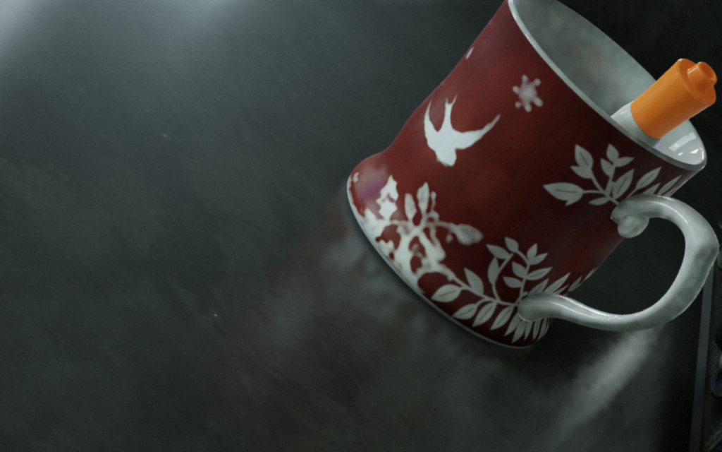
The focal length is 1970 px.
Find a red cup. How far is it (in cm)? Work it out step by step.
Location: (481, 251)
Edges: (432, 92), (679, 314)
Apparent span = √((679 - 432)² + (314 - 92)²) = 332 px
Actual span ≈ 11.7 cm
Distance = focal length × actual span / apparent span = 1970 × 11.7 / 332 = 69.4 cm
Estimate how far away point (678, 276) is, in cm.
65.2
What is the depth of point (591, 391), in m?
0.725
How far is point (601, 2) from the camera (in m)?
1.115
